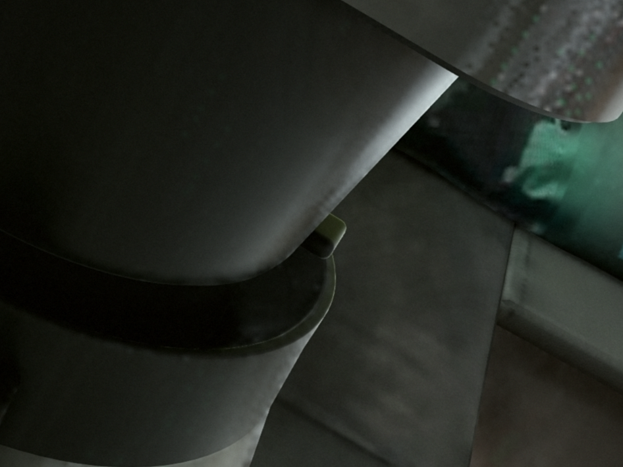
[request] Which object, the spot at (175, 320) or the spot at (195, 118), has more distance to the camera? Reply in plain English.
[reply] Comparing the spot at (175, 320) with the spot at (195, 118), the object at greater depth is the spot at (175, 320).
[request] Which object, the spot at (589, 14) or the spot at (246, 51), has more distance to the camera? Reply in plain English.
[reply] Comparing the spot at (589, 14) with the spot at (246, 51), the object at greater depth is the spot at (246, 51).
[request] Which object, the spot at (27, 287) or the spot at (172, 143), has more distance to the camera? Reply in plain English.
[reply] Comparing the spot at (27, 287) with the spot at (172, 143), the object at greater depth is the spot at (27, 287).
[request] Say the depth of the spot at (66, 288). Reply in plain English.
[reply] The camera's distance to the spot at (66, 288) comes out to 27.9 centimeters.
